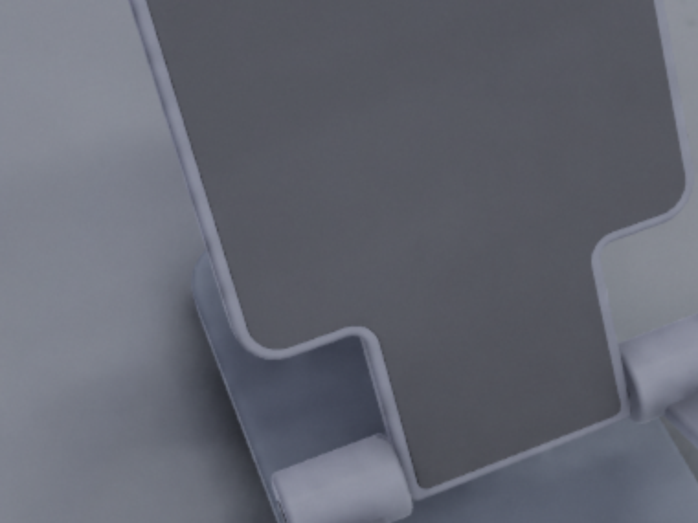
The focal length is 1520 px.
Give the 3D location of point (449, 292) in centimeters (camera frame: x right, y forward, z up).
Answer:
(1.3, 19.6, -0.4)

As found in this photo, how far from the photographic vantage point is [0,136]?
0.312 meters

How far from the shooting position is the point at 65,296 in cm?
28.6

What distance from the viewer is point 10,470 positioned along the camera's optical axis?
0.866ft

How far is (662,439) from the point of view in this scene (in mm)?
246

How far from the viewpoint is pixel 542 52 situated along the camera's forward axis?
0.617 ft

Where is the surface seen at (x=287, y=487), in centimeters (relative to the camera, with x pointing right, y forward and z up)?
(-0.8, 20.0, -2.9)

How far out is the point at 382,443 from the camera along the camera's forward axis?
203mm

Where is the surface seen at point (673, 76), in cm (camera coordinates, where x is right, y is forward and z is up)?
(4.2, 19.4, 2.4)

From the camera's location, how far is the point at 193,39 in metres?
0.176

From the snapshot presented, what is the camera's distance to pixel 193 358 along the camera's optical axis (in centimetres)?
27.5

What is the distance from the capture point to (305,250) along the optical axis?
0.189 metres

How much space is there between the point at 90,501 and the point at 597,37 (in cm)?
12.2

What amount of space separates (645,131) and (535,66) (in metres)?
0.018

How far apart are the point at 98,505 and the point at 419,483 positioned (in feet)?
0.245

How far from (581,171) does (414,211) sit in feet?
0.075

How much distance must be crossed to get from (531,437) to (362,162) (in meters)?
0.047
